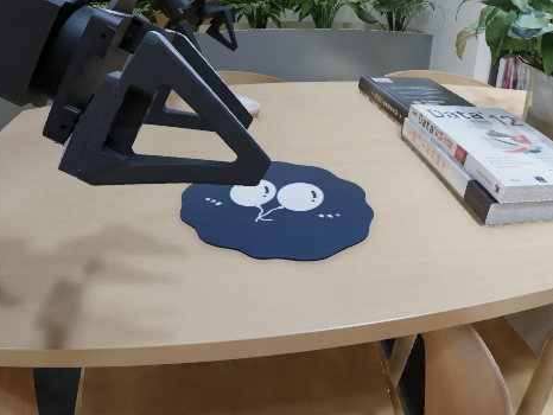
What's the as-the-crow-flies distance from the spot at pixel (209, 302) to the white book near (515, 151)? 43.0 cm
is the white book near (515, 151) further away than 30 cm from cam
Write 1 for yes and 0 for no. 1
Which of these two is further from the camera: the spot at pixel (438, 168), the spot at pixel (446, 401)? the spot at pixel (438, 168)
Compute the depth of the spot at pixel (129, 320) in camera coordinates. 31.1 cm
